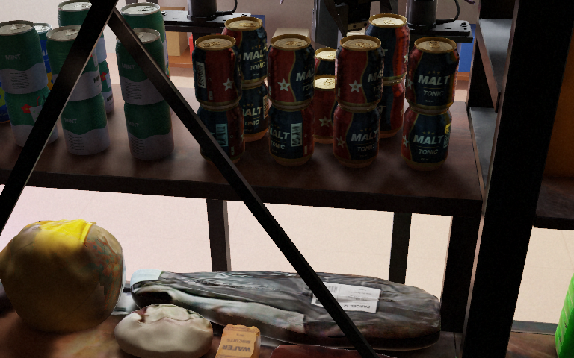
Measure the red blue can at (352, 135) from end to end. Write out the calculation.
Actual span ≈ 6.4 cm
Edge pixels: (333, 134), (379, 137)
Span in pixels = √((379 − 333)² + (137 − 134)²) = 46 px
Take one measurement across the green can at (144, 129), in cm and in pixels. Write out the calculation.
Actual span ≈ 6.5 cm
Edge pixels: (127, 131), (172, 127)
Span in pixels = √((172 − 127)² + (131 − 127)²) = 45 px
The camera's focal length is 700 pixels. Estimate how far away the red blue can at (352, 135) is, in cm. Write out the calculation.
Distance = focal length × actual span / span in pixels = 700 × 6.4 / 46 = 97.4 cm
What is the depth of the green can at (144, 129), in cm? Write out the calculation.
Distance = focal length × actual span / span in pixels = 700 × 6.5 / 45 = 101.1 cm
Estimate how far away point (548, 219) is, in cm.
88.0
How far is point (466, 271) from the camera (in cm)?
131.5
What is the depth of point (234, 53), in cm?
91.4
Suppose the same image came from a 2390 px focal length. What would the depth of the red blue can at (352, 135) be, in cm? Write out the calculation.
Distance = focal length × actual span / span in pixels = 2390 × 6.4 / 46 = 332.5 cm
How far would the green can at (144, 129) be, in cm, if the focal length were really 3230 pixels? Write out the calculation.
Distance = focal length × actual span / span in pixels = 3230 × 6.5 / 45 = 466.6 cm
